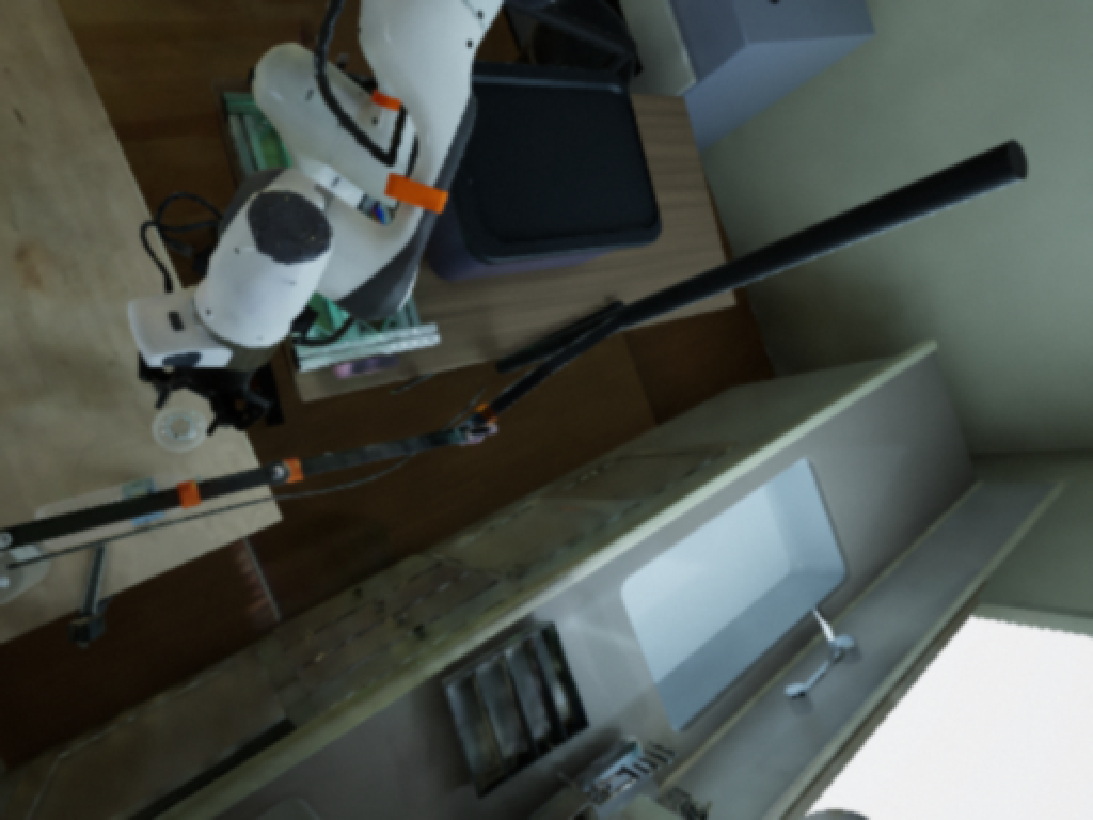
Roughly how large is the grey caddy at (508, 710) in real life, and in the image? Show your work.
Actual size ~ 23.4 cm
Endpoints: (459, 740), (572, 673)
Size in pixels = sqrt((572 - 459)**2 + (740 - 673)**2) = 131 px
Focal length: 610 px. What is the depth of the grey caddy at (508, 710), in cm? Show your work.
Distance = focal length * actual size / size in pixels = 610 * 23.4 / 131 = 109.0 cm
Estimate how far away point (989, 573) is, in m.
1.577
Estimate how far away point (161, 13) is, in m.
1.771
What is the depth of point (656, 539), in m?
1.351
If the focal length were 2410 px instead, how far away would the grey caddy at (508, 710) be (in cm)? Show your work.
Distance = focal length * actual size / size in pixels = 2410 * 23.4 / 131 = 430.5 cm
